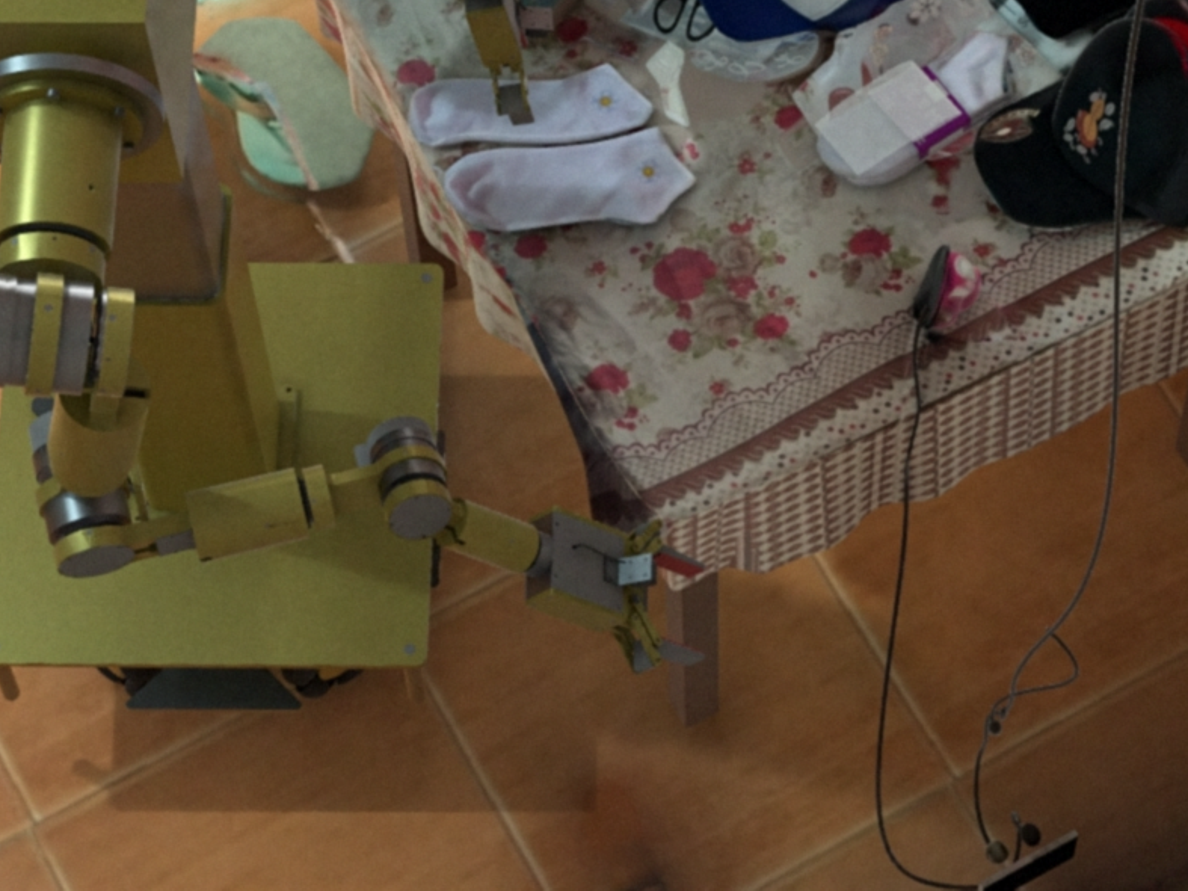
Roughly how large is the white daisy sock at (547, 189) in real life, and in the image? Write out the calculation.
True span ≈ 25.5 cm
Endpoints: (448, 203), (688, 170)
Apparent span = √((688 - 448)² + (203 - 170)²) = 242 px
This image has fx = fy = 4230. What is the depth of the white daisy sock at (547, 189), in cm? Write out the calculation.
Depth = focal length · true span / apparent span = 4230 · 25.5 / 242 = 445.7 cm
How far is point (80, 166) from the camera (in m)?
3.660
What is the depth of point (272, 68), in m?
5.273
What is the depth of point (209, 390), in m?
4.483
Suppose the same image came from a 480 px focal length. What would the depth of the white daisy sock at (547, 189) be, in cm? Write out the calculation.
Depth = focal length · true span / apparent span = 480 · 25.5 / 242 = 50.6 cm
